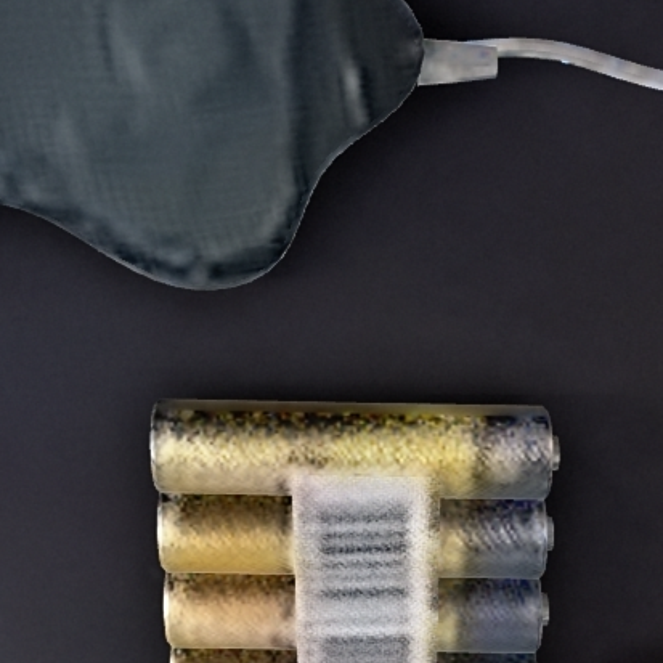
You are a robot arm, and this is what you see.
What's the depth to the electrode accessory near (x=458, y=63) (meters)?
0.153 meters
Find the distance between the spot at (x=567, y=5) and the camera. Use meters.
0.155 meters
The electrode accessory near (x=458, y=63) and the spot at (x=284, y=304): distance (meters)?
0.032 meters
